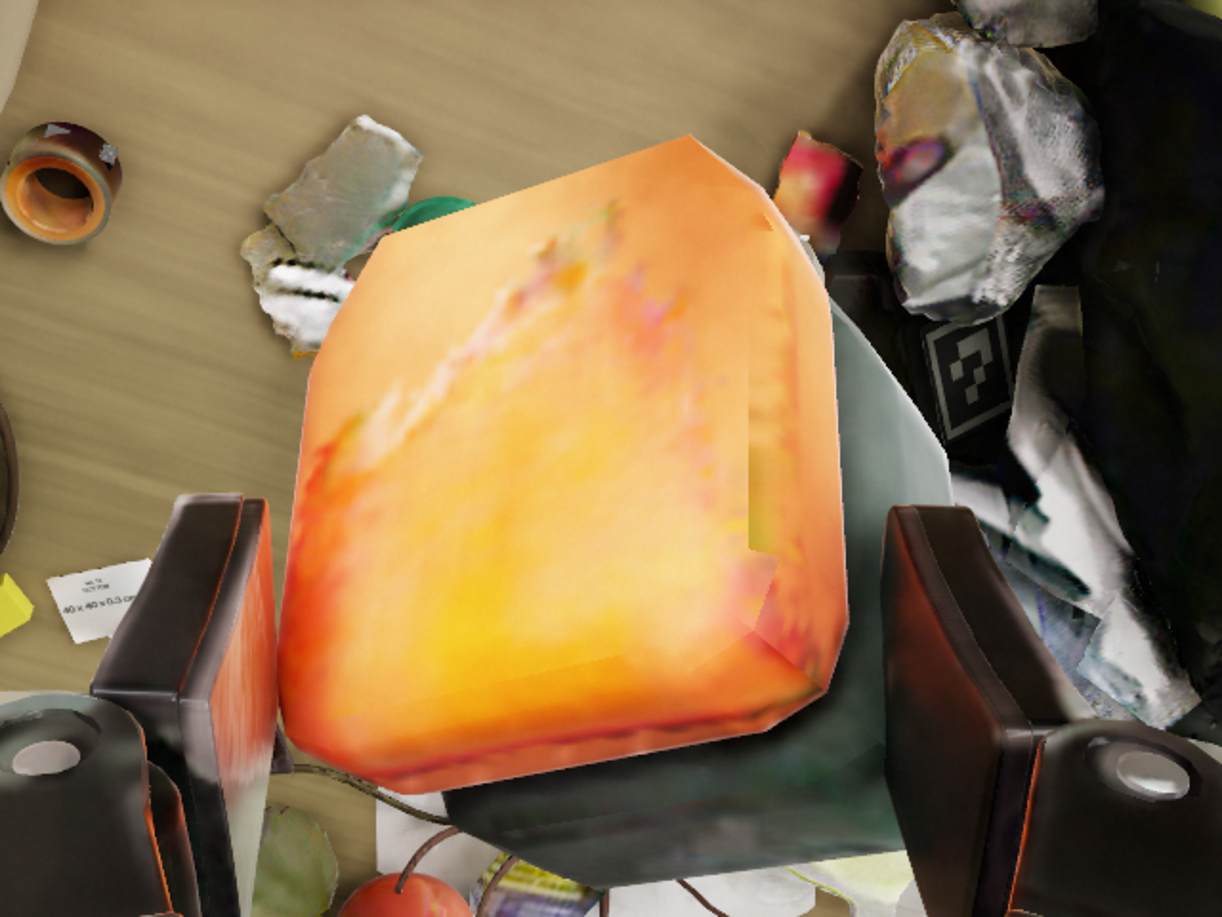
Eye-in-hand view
Input: 0.9 inches wide hole, the hollow cylinder at pixel (18, 182) pass or not
Write 1 for yes and 0 for no.
Output: 0
Input: Which is closer to the camera if you compare the hollow cylinder at pixel (18, 182) and the orange block at pixel (512, 581)? Reply in plain English.
Output: The orange block is nearer.
Input: Tell me how far into the scene the crumpled bag at pixel (959, 256) sits, measured from the camera. Reply in plain English.
Output: 24.6 inches from the camera.
